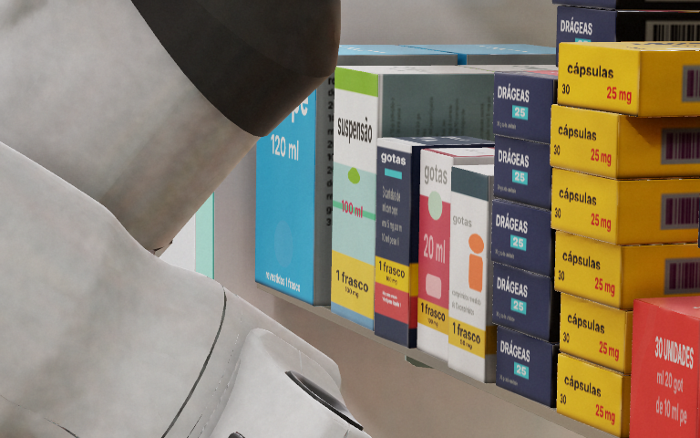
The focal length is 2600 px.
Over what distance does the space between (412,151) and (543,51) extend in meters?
0.18

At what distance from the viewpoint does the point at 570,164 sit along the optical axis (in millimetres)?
959

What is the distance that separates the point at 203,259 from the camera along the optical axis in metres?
1.33

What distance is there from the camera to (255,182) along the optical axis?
1.32 m

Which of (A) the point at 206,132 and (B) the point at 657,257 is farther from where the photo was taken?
(B) the point at 657,257

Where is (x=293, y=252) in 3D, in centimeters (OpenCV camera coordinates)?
(-2.7, 1.6, 124.6)

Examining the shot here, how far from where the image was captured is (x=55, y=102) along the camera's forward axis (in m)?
0.82

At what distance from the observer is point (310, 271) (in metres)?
1.23

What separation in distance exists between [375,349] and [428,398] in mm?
41

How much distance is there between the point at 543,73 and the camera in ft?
3.31

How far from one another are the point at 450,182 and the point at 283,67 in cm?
27.4

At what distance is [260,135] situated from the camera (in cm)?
84.2

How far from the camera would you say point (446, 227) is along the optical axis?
1083 mm

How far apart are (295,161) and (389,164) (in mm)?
117

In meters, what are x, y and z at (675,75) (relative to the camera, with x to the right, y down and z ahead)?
(0.115, -0.051, 0.921)

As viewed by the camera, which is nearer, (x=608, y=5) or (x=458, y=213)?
(x=608, y=5)

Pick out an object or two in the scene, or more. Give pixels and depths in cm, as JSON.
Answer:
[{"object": "narrow yellow box", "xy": [614, 80], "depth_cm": 92.9}]
